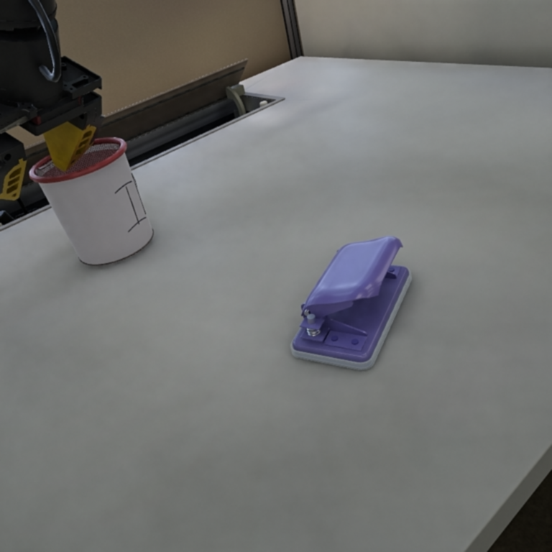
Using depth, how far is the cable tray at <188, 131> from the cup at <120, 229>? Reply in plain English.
About 44 cm apart.
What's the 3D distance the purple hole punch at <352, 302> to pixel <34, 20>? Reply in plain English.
Roughly 28 cm in a straight line.
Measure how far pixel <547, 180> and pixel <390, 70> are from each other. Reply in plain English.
They're about 46 cm apart.
